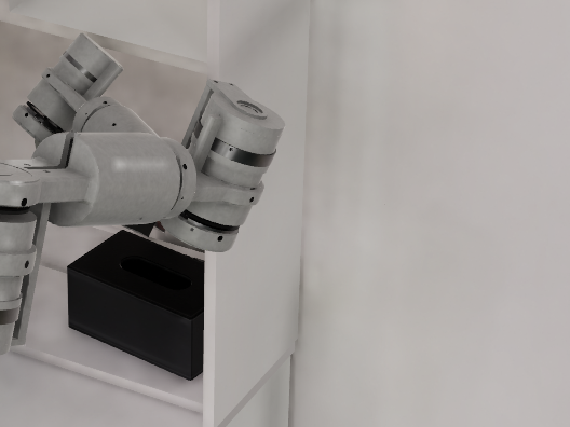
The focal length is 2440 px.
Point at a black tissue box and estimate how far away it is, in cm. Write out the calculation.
Location: (125, 298)
Opposite edges: (121, 350), (165, 247)
Size in pixels = sqrt((165 - 121)^2 + (350 - 247)^2) = 112 px
Physical size: about 15.2 cm
Distance from the camera = focal length * physical size / size in pixels = 2440 * 15.2 / 112 = 331.1 cm
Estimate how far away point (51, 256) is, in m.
3.398
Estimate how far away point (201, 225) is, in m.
2.553
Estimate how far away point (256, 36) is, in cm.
287.6
